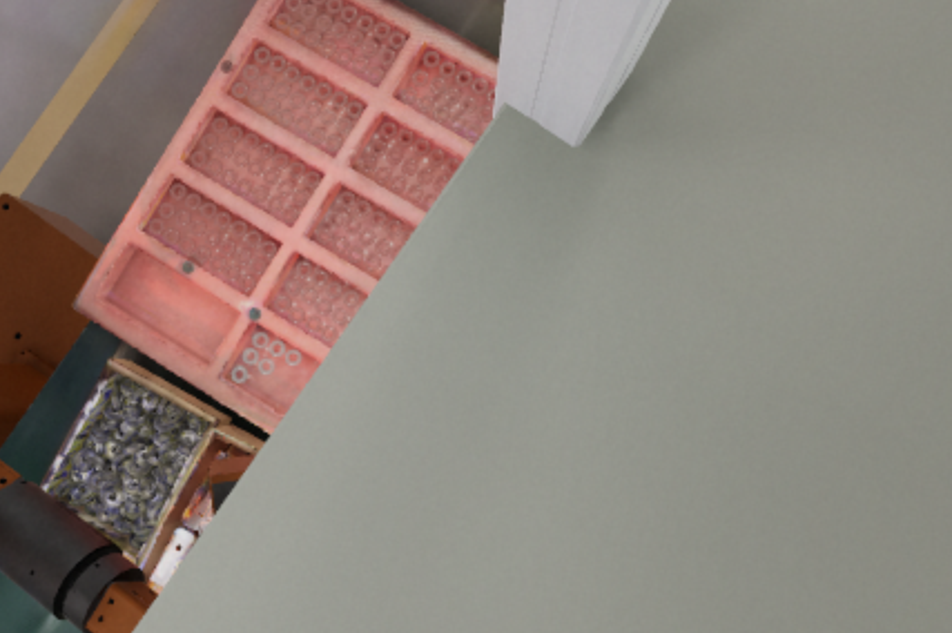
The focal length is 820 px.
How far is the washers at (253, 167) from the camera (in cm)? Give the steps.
Physical size: about 12.8 cm
Edge pixels: (201, 136), (307, 200)
Size in pixels = sqrt((307 - 201)^2 + (200 - 136)^2) = 124 px
Distance = focal length * physical size / size in pixels = 820 * 12.8 / 124 = 84.6 cm
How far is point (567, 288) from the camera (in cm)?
35.2
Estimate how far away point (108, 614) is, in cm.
51.3
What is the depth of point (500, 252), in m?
0.355
